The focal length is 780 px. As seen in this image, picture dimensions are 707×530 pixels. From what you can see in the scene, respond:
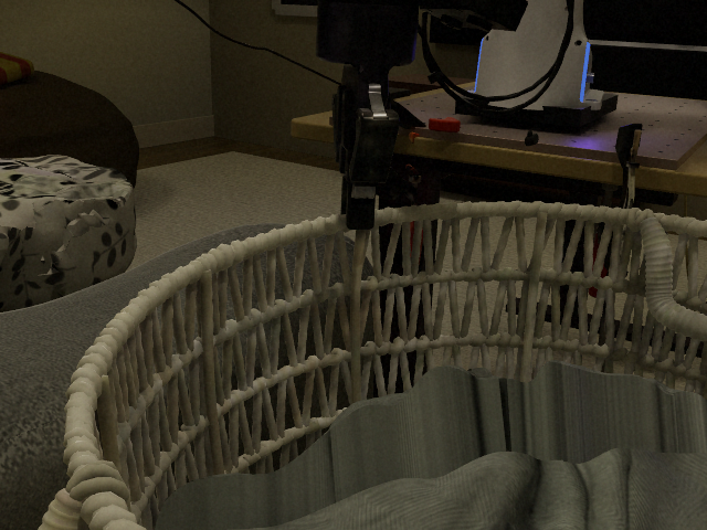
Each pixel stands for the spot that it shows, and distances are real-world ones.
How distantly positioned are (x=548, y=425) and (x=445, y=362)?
0.616 feet

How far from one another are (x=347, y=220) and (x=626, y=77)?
3.732 feet

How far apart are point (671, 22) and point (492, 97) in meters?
1.078

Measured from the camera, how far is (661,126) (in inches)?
42.96

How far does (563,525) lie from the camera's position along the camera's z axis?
0.382 metres

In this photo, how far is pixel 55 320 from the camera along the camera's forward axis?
2.195 feet

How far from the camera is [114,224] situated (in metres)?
1.172

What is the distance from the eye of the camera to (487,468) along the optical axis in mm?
397

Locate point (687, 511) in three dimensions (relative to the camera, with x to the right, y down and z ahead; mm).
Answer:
(170, 126, 399)

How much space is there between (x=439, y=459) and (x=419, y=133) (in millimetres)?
590

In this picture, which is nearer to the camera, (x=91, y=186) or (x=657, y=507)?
(x=657, y=507)

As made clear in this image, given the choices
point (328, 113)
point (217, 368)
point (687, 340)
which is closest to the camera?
point (217, 368)

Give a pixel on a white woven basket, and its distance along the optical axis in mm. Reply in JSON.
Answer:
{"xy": [98, 489], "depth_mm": 297}

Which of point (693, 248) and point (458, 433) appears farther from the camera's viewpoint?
point (693, 248)

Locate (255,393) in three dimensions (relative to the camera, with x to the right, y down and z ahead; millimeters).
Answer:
(-76, 100, 609)

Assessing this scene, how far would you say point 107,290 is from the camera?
0.755 m

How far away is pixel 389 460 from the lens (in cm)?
50.4

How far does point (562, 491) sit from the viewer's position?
0.403 m
